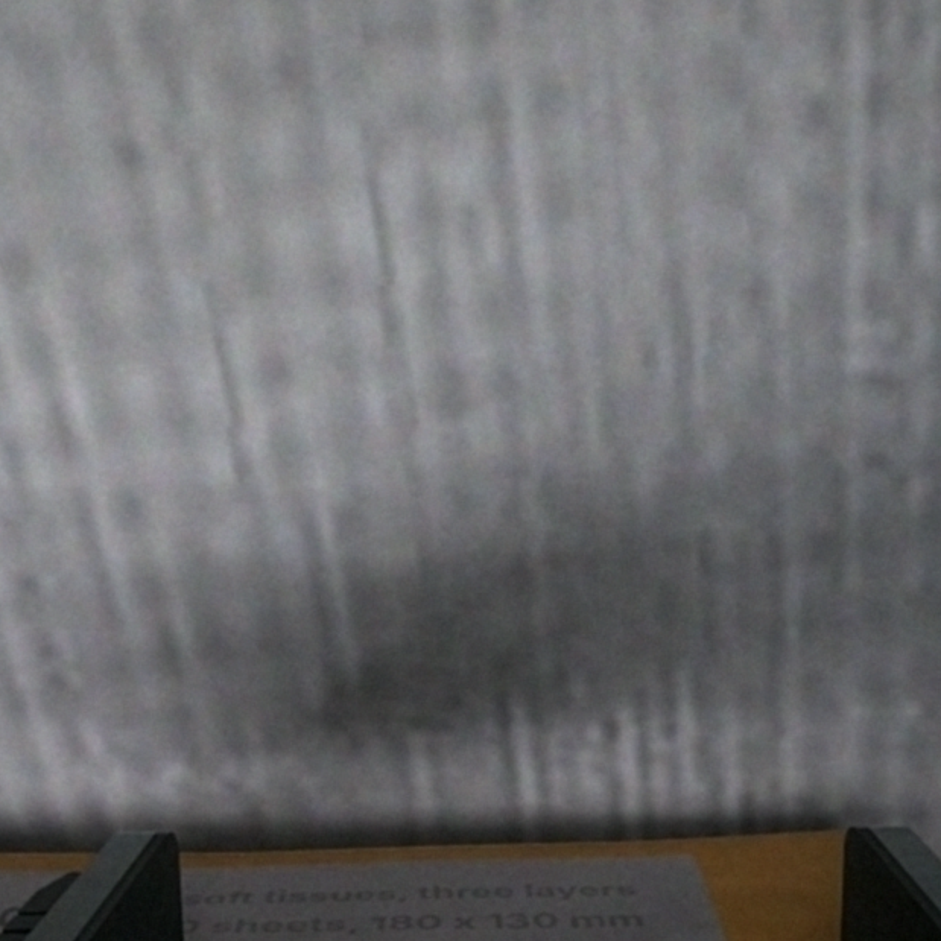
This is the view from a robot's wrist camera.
Question: Which way must you shift to be aligned with pixel x=356, y=722: left or right?
Answer: left

Question: Which way must you shift to be aligned with pixel x=364, y=396: left or right?
Answer: left

Question: Which way must you shift to be aligned with pixel x=807, y=865: left or right?
Answer: right

Question: Would moving the gripper 2 inches in its pointing direction leave it still before pixel x=356, y=722? (Y/N)
Answer: N.

